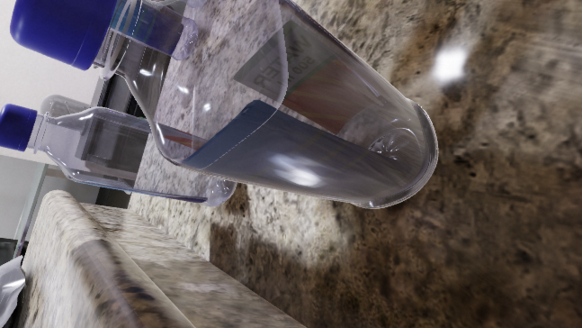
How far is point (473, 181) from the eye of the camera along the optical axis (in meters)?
0.164

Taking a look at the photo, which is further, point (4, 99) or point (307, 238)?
point (4, 99)

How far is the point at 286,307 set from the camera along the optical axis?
23.7 cm

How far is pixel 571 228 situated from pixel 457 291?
56mm

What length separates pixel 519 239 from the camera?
144 millimetres

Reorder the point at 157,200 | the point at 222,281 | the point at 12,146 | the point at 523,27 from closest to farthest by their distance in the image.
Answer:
the point at 523,27, the point at 12,146, the point at 222,281, the point at 157,200

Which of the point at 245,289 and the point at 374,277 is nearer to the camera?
the point at 374,277

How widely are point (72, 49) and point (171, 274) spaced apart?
0.215m

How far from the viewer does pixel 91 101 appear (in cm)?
151.6

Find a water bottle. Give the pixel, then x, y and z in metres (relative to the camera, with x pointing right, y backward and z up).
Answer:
(317, 102), at (0.009, -0.106, 0.020)

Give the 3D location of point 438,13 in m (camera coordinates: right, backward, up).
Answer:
(0.092, -0.202, 0.093)

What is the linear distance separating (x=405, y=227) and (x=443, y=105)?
0.073 meters

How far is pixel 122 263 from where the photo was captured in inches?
8.83

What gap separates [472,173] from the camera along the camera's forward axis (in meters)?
0.165

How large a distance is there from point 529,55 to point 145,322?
0.738ft

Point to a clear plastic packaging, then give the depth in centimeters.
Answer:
(9, 296), 34.7 centimeters

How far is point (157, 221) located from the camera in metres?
0.450

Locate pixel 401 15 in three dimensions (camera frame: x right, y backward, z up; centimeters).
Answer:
(7.6, -22.3, 10.2)

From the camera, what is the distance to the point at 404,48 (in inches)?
8.47
